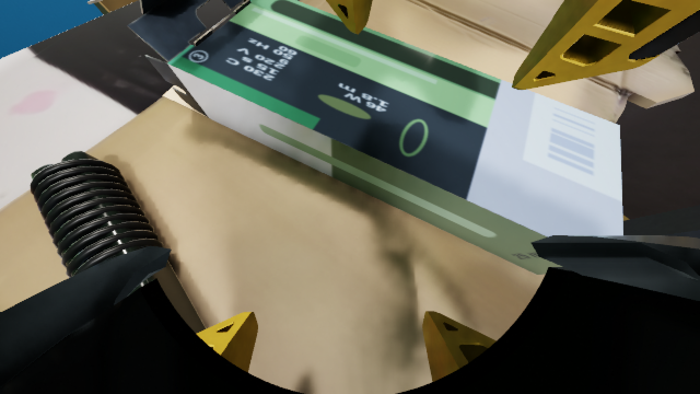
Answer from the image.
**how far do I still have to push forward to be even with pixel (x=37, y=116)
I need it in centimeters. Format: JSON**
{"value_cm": 17}

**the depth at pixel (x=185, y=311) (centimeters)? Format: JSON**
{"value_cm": 14}

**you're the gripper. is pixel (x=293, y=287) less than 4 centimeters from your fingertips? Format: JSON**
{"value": false}

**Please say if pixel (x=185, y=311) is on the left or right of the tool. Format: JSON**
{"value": "left"}

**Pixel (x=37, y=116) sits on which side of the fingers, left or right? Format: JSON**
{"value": "left"}

